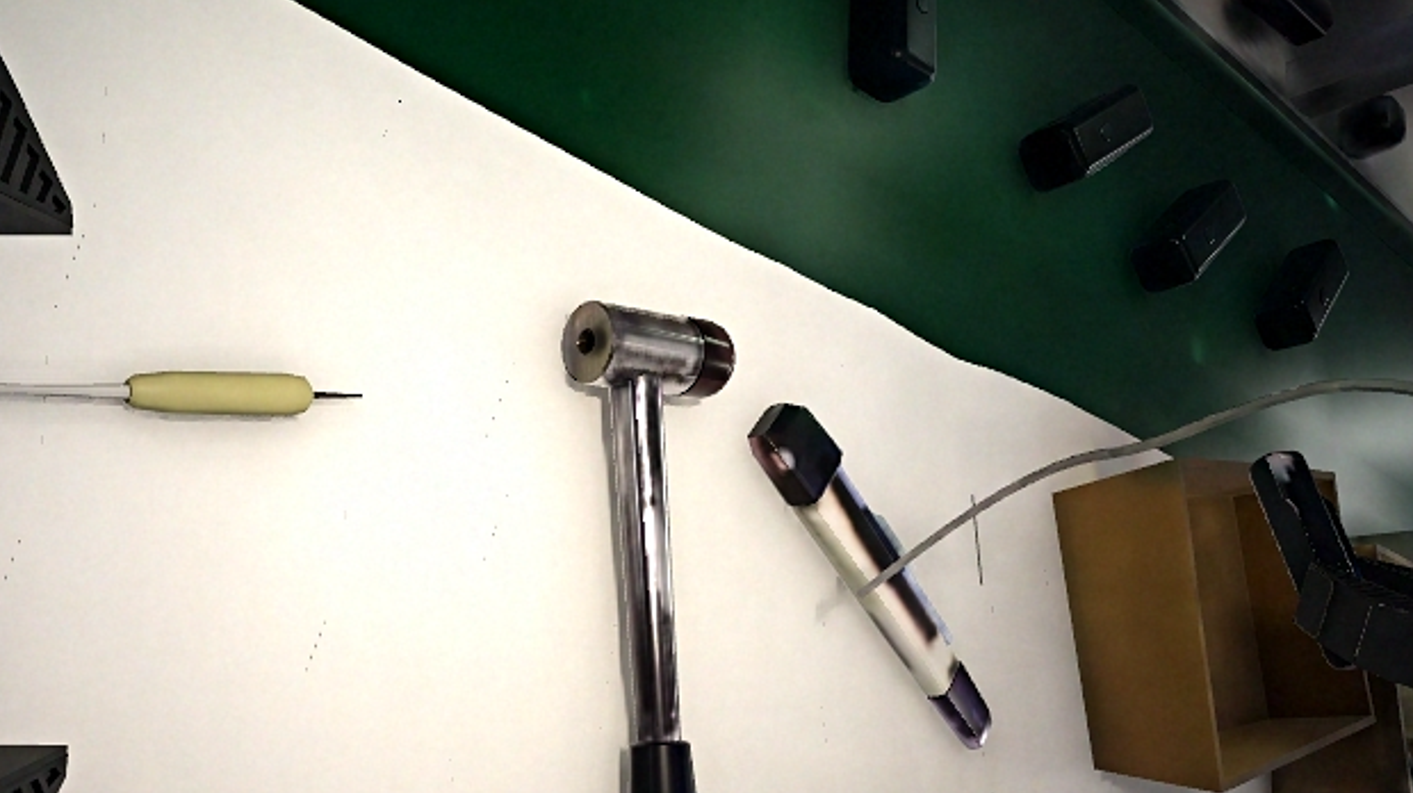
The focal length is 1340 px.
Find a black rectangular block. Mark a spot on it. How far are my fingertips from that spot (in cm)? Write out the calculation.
Where the fingertips would meet: pixel (3, 489), depth ≈ 19.8 cm
Black rectangular block: pixel (887, 55), depth ≈ 58.7 cm
Forward = object depth - fingertip depth = 58.7 - 19.8 = 38.9 cm
Right of the fingertips ≈ 22.8 cm
Down from the fingertips ≈ -18.3 cm
Total distance = √(forward² + right² + down²) = √(38.9² + 22.8² + (-18.3)²) = 48.7 cm
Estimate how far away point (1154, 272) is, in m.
0.746
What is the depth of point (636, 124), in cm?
51.6
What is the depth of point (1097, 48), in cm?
77.8
